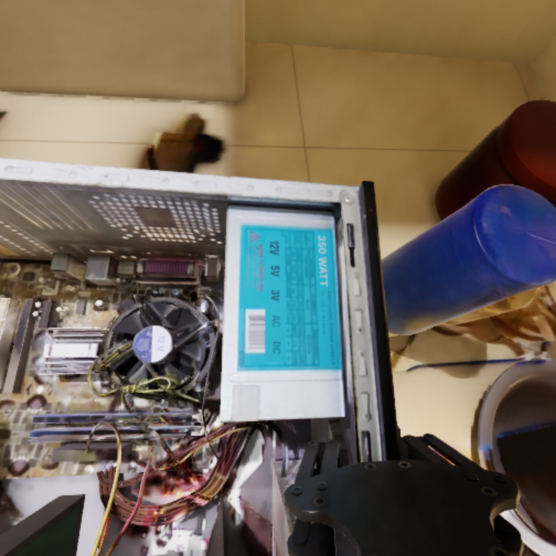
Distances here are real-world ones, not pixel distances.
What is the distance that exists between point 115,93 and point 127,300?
0.993 feet

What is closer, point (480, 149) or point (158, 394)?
point (158, 394)

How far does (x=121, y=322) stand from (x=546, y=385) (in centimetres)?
48.6

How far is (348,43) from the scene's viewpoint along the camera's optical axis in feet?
1.627

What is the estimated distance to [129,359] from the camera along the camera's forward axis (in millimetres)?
273

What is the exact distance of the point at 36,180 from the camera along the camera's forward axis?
0.176m

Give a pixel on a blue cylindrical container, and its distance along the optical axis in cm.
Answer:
(419,274), 21.9 cm

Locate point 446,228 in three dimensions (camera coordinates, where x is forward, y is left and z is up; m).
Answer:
(0.197, -0.114, 0.032)

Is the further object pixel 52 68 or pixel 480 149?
pixel 52 68

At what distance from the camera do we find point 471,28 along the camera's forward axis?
48.5 cm

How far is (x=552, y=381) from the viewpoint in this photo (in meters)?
0.338

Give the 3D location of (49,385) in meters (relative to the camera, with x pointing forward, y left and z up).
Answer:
(0.285, 0.219, -0.105)

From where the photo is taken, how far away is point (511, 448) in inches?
12.72

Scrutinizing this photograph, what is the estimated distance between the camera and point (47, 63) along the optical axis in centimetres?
37.5

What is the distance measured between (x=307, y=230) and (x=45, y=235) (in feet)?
0.786

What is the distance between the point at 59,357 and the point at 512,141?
0.494m

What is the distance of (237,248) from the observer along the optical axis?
0.620 feet

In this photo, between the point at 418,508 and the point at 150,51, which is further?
the point at 150,51
